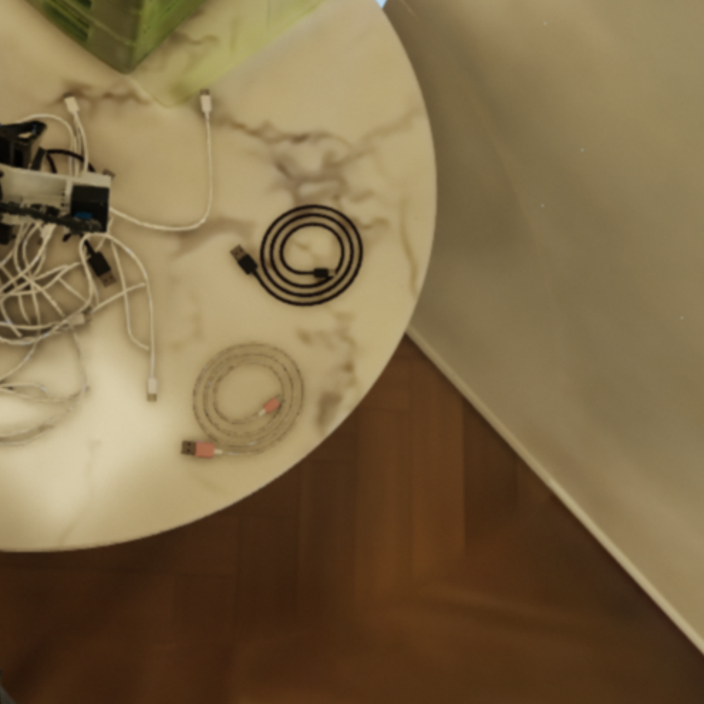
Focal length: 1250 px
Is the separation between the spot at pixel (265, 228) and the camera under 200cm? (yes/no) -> yes
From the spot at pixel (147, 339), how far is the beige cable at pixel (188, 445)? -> I'd say 11cm.
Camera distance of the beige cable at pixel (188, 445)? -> I'd estimate 120cm.
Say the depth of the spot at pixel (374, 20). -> 139cm or so.
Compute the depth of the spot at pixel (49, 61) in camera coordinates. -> It's about 128cm away.
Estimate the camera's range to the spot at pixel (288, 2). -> It's 137cm away.
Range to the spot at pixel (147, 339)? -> Around 123cm.
